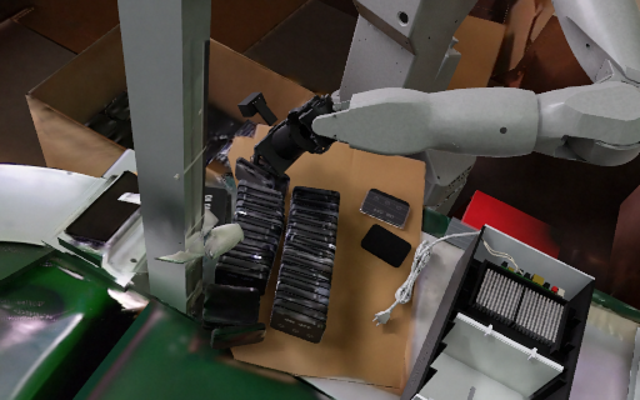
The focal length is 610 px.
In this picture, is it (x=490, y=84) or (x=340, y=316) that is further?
(x=490, y=84)

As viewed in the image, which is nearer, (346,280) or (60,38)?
(346,280)

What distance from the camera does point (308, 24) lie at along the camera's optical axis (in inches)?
107.33

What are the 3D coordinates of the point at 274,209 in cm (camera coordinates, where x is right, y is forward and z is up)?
(-8.0, 106.5, -1.6)

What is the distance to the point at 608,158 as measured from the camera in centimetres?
89.1

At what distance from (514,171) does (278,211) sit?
1588 mm

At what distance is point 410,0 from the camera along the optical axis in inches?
48.42

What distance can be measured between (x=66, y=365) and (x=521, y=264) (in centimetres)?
76.6

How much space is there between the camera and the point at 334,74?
255.8cm

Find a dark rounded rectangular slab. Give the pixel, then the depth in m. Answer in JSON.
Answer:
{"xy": [249, 214], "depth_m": 1.046}

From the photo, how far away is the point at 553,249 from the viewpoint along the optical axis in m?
1.606

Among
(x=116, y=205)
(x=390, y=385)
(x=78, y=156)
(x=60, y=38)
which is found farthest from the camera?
(x=60, y=38)

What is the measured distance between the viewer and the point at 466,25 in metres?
2.328

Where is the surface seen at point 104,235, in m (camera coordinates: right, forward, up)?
(-0.360, 1.012, -0.060)

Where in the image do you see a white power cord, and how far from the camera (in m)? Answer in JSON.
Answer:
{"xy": [405, 291], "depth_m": 1.059}

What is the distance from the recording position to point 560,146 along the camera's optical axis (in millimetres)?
939

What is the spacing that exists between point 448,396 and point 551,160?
1737 millimetres

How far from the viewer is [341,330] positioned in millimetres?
1015

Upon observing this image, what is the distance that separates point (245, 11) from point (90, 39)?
2.199 feet
